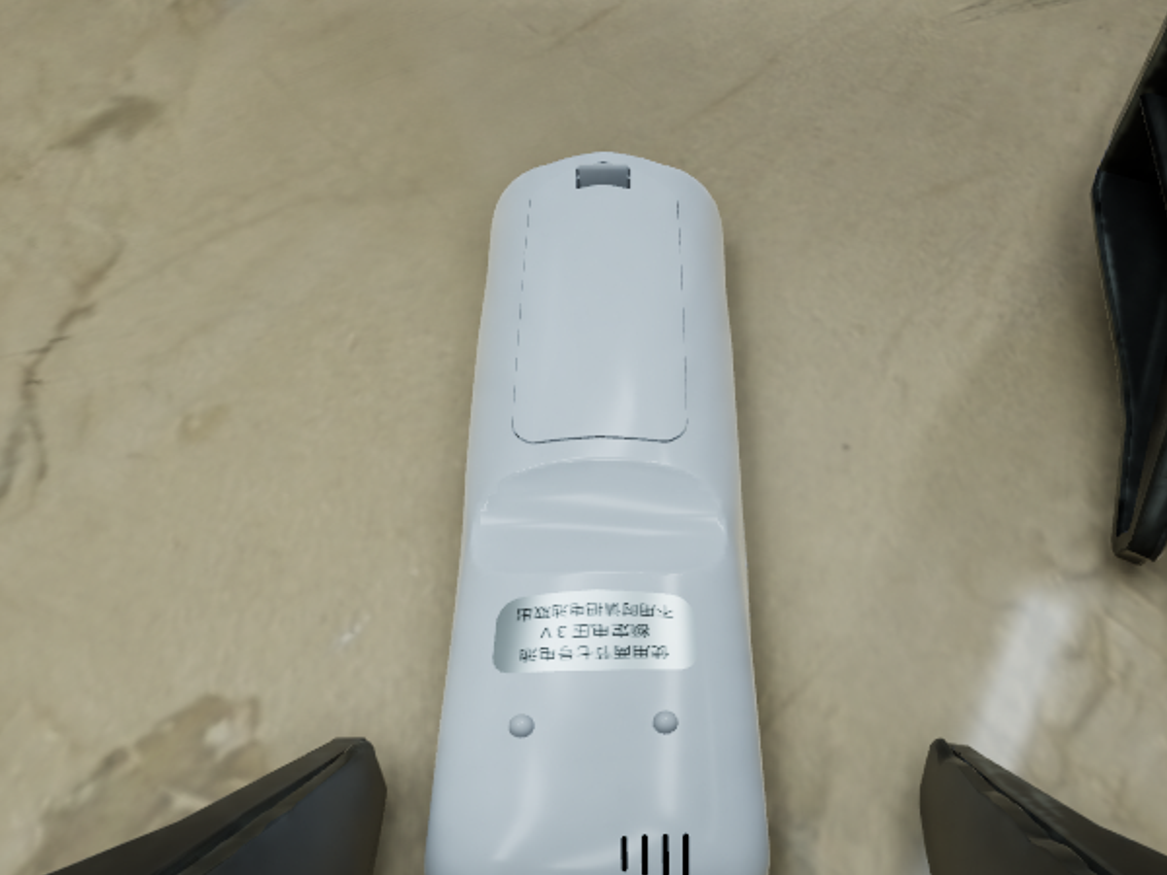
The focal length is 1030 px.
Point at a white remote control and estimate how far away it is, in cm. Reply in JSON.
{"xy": [537, 831], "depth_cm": 12.8}
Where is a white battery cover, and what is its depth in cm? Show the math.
Pixel: (603, 302)
Opposite edges: (521, 303), (682, 303)
Apparent size = 682 − 521 = 161 px
Physical size ≈ 2.7 cm
Distance = focal length × physical size / apparent size = 1030 × 2.7 / 161 = 17.3 cm
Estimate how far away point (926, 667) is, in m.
0.16
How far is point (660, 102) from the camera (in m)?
0.24
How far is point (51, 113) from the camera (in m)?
0.23
